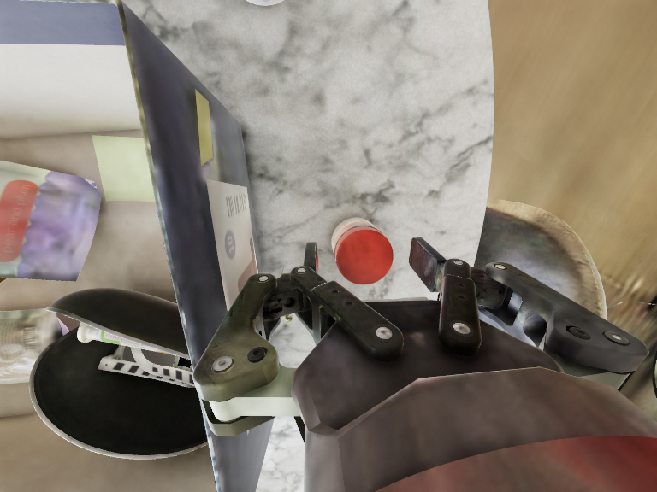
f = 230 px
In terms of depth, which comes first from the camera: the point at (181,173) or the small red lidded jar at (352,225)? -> the point at (181,173)
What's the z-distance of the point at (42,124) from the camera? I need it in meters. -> 0.167 m
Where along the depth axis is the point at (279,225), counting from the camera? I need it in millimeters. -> 218 mm
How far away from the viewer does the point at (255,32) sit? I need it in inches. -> 7.1 in
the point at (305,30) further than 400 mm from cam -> no
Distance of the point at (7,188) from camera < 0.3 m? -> yes
